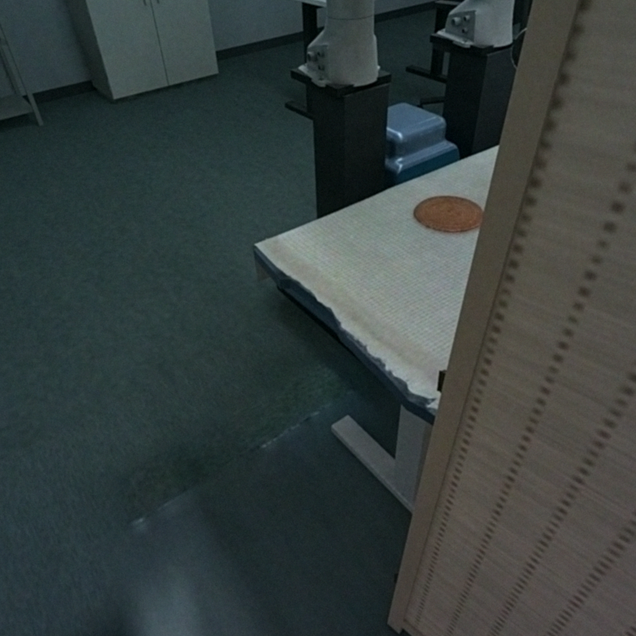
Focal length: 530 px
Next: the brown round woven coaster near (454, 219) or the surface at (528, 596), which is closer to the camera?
Comparing the brown round woven coaster near (454, 219) with the surface at (528, 596), the nearer to the camera is the surface at (528, 596).
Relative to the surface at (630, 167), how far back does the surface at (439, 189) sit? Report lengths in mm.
In this image, the surface at (439, 189) is behind the surface at (630, 167) by roughly 911 mm.
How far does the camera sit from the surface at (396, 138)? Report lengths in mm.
The picture puts the surface at (396, 138) at a depth of 1524 mm.
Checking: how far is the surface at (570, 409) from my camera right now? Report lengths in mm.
The depth at the surface at (570, 409) is 560 mm.
